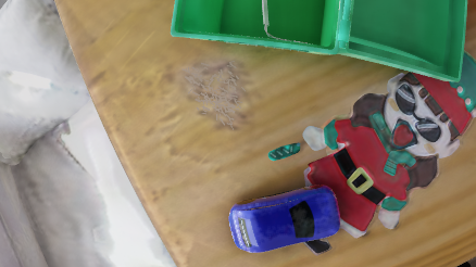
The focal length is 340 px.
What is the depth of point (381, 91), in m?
0.197
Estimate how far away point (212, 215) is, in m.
0.225
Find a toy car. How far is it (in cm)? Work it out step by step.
Position in the image: (264, 226)
Edge pixels: (231, 231), (337, 207)
Span in pixels = sqrt((337 - 231)^2 + (231 - 207)^2) = 109 px
Physical span: about 6.7 cm
Depth = focal length * physical span / span in pixels = 340 * 6.7 / 109 = 20.9 cm
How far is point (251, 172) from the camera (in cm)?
21.7
